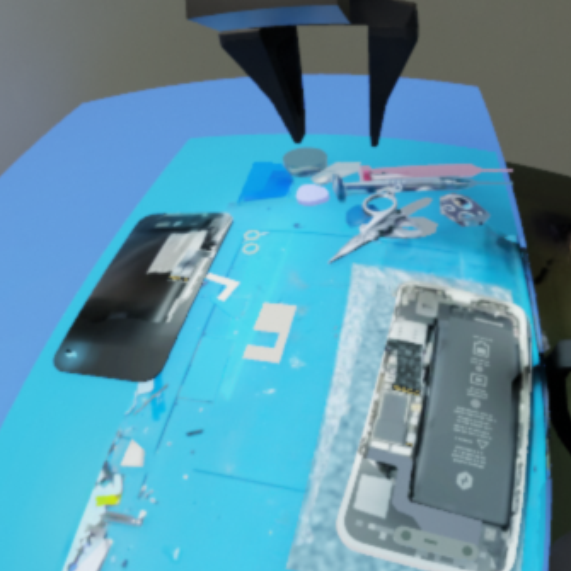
Query: Checking: how far is the black phone screen located at column 159, row 304 from my camera right now? Reply in plain English.
Result: Around 25.8 centimetres.
Query: Tell which is farther away: pixel column 343, row 479 or pixel column 292, row 130. Reply in plain English.
Result: The more distant is pixel column 292, row 130.
Query: Depth to pixel column 193, row 403, please. Reply in plain English.
Result: Maybe 20.9 centimetres.
Query: How far off is pixel column 205, row 491 from the black phone screen located at column 159, row 304? Reply in plain English.
Result: My estimate is 12.0 centimetres.
Query: Depth reading at pixel column 43, row 486? Reply in plain English.
Result: Roughly 18.2 centimetres from the viewpoint.
Query: Depth estimate for pixel column 234, row 537, please. Reply in plain English.
Result: I'd say 15.9 centimetres.
Query: How far back from the lens is pixel column 96, row 534? Reply in plain English.
Result: Around 16.3 centimetres.
